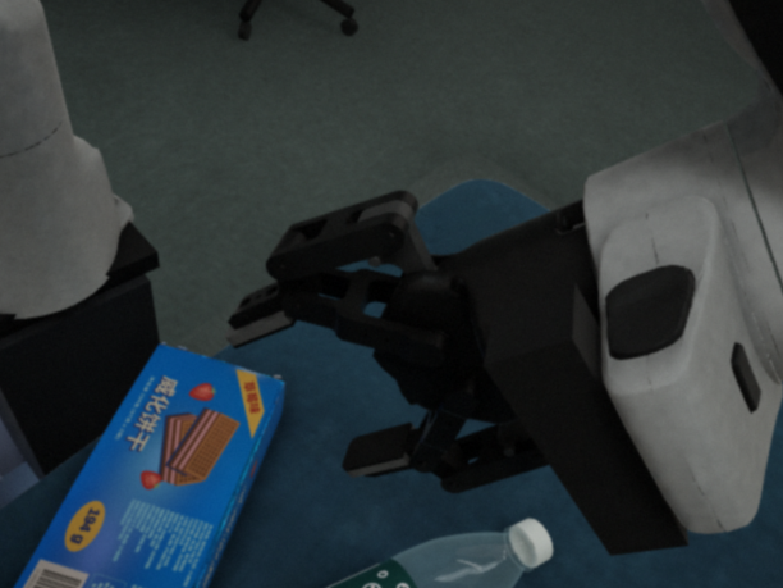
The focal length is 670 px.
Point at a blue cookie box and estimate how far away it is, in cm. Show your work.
Position in the image: (170, 539)
Edge pixels: (71, 488), (222, 552)
Apparent size = sqrt((222 - 71)^2 + (552 - 488)^2) = 164 px
Actual size ≈ 10.0 cm
Distance from the camera = focal length * actual size / apparent size = 670 * 10.0 / 164 = 40.9 cm
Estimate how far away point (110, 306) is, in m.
0.572
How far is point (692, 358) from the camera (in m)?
0.162
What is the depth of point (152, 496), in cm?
41.9
